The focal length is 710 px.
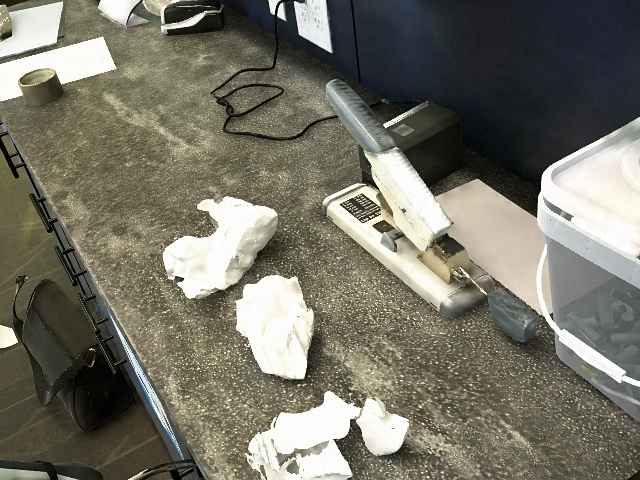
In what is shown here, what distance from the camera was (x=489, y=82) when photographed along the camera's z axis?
1.07 meters

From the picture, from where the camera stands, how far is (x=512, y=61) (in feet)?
3.32

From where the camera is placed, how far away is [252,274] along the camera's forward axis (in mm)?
1012

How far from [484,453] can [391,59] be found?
0.77m

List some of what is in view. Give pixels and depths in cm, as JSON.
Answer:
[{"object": "white crumpled paper", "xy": [291, 449], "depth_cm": 70.6}, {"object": "black bag", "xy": [79, 359], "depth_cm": 179.1}, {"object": "black cord", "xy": [270, 68], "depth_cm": 151.0}, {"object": "heavy duty stapler", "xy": [390, 232], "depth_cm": 100.7}]

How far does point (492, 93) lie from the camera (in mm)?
1080

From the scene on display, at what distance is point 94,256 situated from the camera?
3.588 feet

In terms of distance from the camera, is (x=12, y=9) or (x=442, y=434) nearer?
(x=442, y=434)

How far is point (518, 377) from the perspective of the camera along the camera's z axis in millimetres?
812

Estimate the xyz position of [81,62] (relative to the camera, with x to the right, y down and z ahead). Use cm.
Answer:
(-56.5, -42.1, 168.7)

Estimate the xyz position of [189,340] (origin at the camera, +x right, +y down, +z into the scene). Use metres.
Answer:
(-0.170, 0.131, 0.926)

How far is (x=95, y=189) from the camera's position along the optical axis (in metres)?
1.24

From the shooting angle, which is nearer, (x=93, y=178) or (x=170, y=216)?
(x=170, y=216)

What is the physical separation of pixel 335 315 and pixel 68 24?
4.521 feet

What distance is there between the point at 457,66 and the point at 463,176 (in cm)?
17.4

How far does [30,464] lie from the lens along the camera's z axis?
31.14 inches

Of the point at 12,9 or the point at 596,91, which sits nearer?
the point at 596,91

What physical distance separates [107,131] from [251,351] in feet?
2.31
